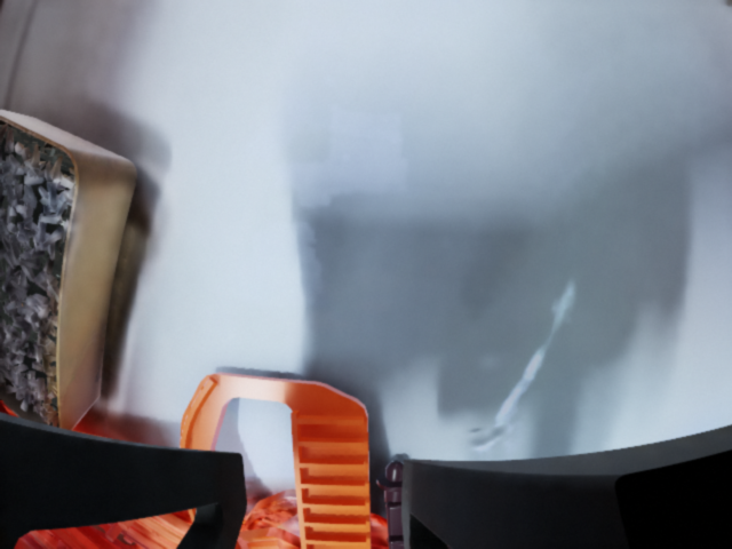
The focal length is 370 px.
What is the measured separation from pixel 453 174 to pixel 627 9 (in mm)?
75

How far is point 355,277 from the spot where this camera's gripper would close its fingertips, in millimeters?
49

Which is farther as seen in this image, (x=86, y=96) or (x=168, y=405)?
(x=168, y=405)

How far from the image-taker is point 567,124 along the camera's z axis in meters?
0.08

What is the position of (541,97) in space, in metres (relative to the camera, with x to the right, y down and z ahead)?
(0.042, -0.043, 0.077)

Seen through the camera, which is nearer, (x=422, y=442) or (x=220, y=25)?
(x=220, y=25)

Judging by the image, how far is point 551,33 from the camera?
72 mm

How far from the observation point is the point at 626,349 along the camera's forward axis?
0.09 meters

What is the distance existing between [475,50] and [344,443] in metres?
0.10

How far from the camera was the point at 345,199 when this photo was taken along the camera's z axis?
8.5cm

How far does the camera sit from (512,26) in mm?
72

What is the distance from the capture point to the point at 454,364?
94 mm

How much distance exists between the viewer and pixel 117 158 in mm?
77

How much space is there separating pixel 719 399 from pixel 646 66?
0.13m

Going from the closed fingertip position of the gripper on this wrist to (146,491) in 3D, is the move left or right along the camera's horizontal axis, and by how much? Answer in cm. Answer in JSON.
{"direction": "left", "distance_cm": 1.8}

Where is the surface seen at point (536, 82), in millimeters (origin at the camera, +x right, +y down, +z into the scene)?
(41, -46, 76)

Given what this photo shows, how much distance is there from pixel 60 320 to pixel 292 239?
62 millimetres

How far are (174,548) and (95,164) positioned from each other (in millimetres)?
127

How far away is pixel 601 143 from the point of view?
3.08 inches

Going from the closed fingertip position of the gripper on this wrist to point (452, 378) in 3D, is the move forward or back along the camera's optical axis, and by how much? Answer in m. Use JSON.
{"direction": "forward", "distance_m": 0.024}

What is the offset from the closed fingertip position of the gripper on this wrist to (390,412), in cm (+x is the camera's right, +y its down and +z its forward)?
(1.6, -0.8, 2.7)

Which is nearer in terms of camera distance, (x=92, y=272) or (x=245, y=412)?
(x=92, y=272)

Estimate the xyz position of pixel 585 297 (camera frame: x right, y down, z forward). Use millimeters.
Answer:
(59, 6, 89)

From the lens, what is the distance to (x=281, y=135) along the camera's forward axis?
0.269ft

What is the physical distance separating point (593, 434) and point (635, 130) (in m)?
0.09
